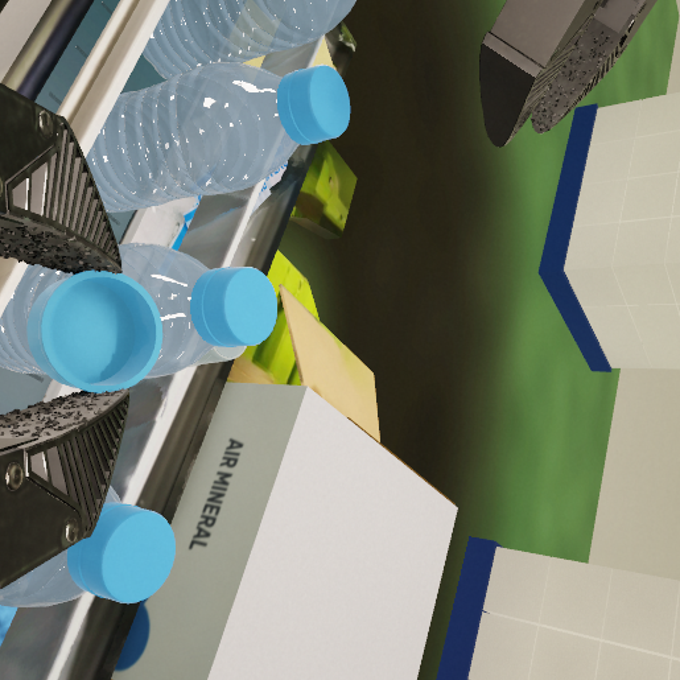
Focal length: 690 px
the loose blue cap at pixel column 93, row 321 distance from viewpoint:
19.9 centimetres
the spot at pixel column 538, row 1-the spot at pixel column 375, row 678 closer to camera:
the spot at pixel column 538, row 1
closer to camera (the spot at pixel column 41, row 437 vs the spot at pixel column 318, row 548):
the spot at pixel column 41, row 437
